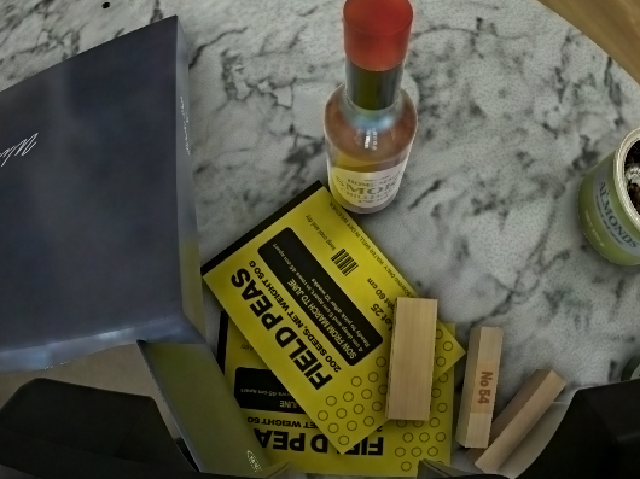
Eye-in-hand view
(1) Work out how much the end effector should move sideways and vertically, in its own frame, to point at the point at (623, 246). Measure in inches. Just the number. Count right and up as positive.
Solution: 7.2, 0.7
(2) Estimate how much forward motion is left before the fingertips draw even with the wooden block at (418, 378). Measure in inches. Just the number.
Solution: 4.4
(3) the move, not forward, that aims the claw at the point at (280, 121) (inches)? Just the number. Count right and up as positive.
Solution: -2.2, 3.4
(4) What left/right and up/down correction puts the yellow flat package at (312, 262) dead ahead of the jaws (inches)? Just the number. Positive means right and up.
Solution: -1.1, 0.1
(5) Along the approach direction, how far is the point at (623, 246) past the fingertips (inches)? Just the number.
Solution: 5.9
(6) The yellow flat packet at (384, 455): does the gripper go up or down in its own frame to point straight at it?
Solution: down
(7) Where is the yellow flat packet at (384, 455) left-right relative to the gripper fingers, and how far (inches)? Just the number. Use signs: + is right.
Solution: 0.8
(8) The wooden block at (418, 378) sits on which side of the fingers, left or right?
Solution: right
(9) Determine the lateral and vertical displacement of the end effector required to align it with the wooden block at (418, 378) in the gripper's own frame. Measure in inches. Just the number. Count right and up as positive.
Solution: 1.5, -1.9
